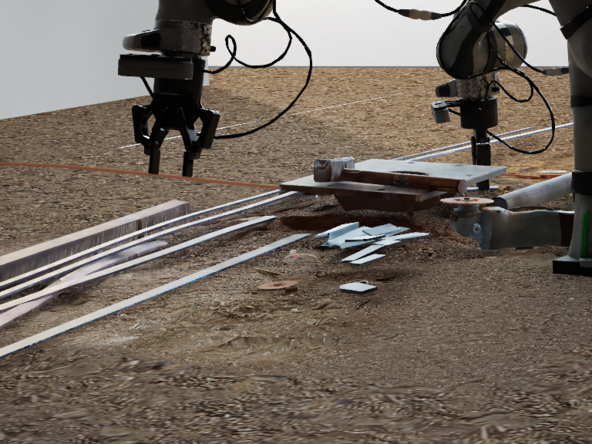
- In this picture, how far from the camera is the flat metal rod near x=256, y=221, in m?
= 4.18
- What depth would a depth sensor at the camera report for point x=576, y=84, in m?
= 3.46
- Where along the depth axis is the grey metal rod near x=107, y=311, counting from the camera, in m?
= 3.41
- Length of the straight line joining the grey metal rod near x=107, y=311 and the angle grinder near x=488, y=228, in m?
= 0.76
- What's the range from the camera to the angle grinder near x=488, y=228, in m?
= 3.83
